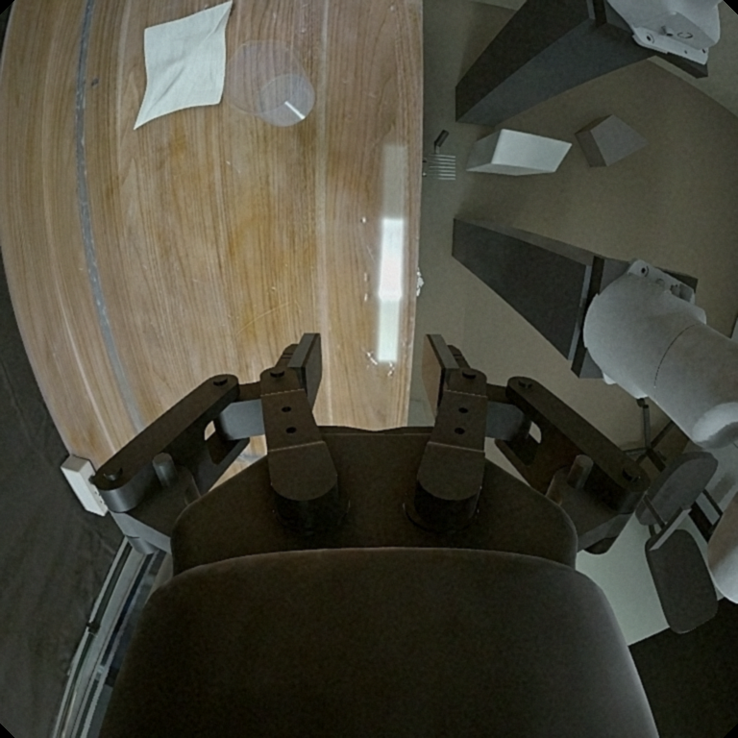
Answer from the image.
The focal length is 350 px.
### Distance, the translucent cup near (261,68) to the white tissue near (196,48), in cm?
It comes to 11.6 cm.

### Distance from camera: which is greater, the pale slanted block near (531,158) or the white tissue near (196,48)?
I'd go with the pale slanted block.

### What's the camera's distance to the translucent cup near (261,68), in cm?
It's about 26.1 cm away.

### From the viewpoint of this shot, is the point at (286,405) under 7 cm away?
No

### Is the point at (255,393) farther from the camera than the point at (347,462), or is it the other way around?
My answer is the point at (255,393).

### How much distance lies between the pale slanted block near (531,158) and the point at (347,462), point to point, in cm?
They're about 103.6 cm apart.

